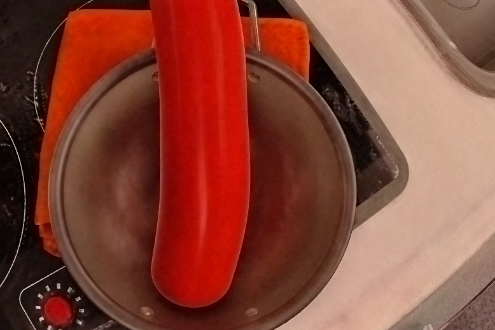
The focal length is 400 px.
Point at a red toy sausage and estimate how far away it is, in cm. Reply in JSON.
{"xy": [191, 199], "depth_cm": 10.9}
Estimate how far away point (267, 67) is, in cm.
13.1
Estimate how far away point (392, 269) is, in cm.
15.4
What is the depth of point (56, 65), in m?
0.161
